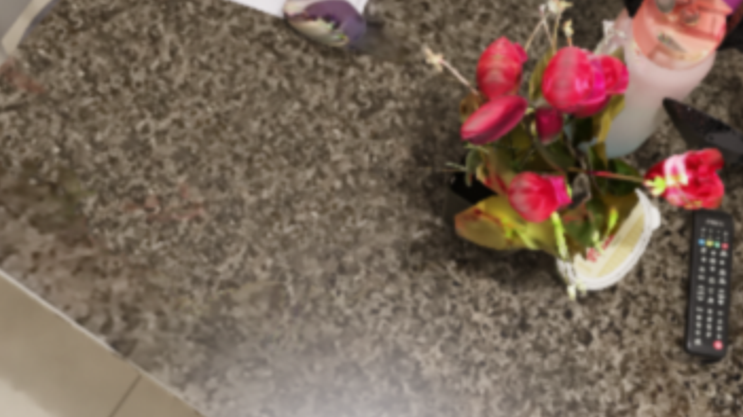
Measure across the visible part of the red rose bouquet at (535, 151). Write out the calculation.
True size ≈ 21.8 cm
Edges: (442, 212), (624, 94)
Size in the image = √((624 − 442)² + (212 − 94)²) = 217 px
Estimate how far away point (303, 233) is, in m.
1.29
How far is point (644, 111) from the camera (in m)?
1.21
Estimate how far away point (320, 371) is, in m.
1.25
